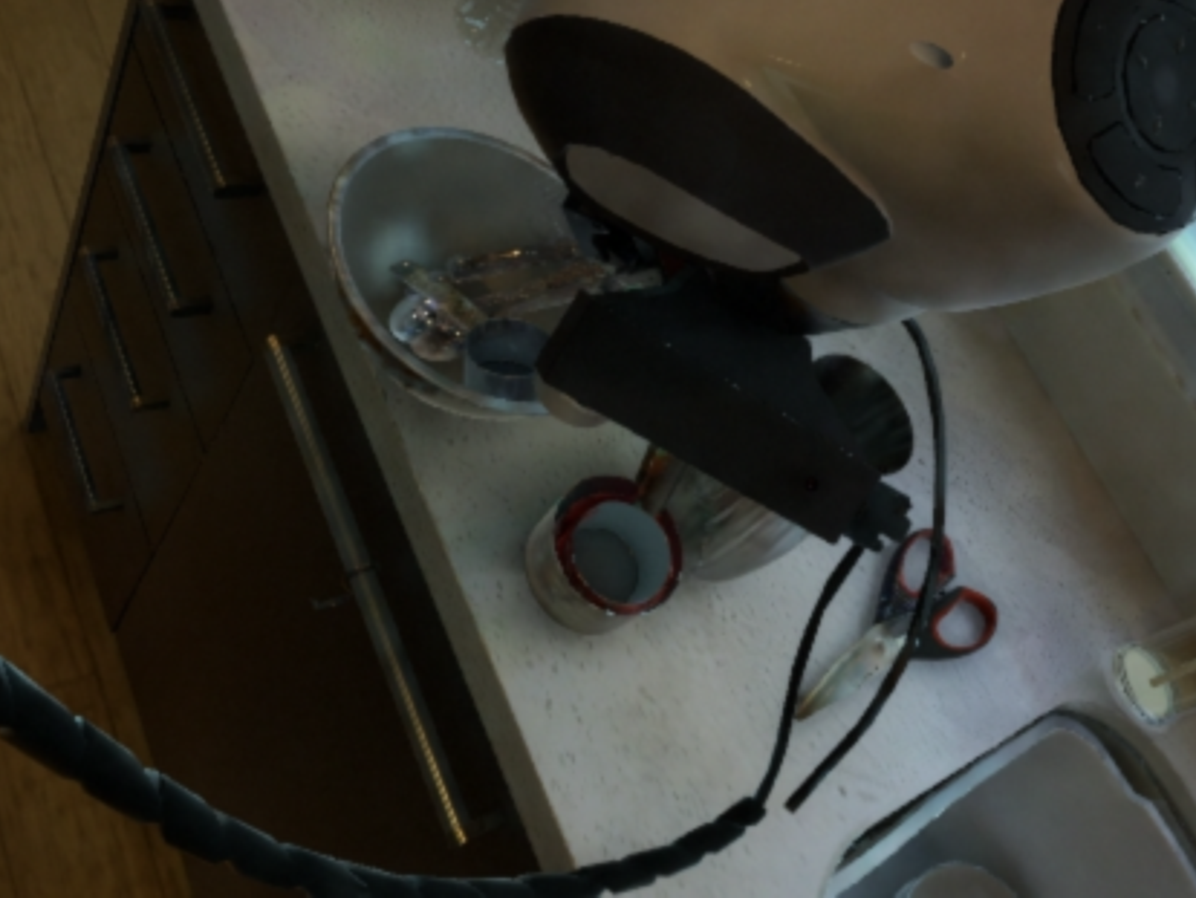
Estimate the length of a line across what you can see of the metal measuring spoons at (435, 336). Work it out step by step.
True span ≈ 4.6 cm
Endpoints: (397, 306), (459, 355)
Apparent span = √((459 - 397)² + (355 - 306)²) = 79 px
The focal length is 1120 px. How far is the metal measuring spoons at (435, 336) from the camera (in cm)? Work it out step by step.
Distance = focal length · true span / apparent span = 1120 · 4.6 / 79 = 65.2 cm
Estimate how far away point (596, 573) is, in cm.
64.5
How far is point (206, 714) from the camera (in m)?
1.057
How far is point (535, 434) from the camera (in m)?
0.695
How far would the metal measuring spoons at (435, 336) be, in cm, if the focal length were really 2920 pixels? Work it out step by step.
Distance = focal length · true span / apparent span = 2920 · 4.6 / 79 = 170.0 cm
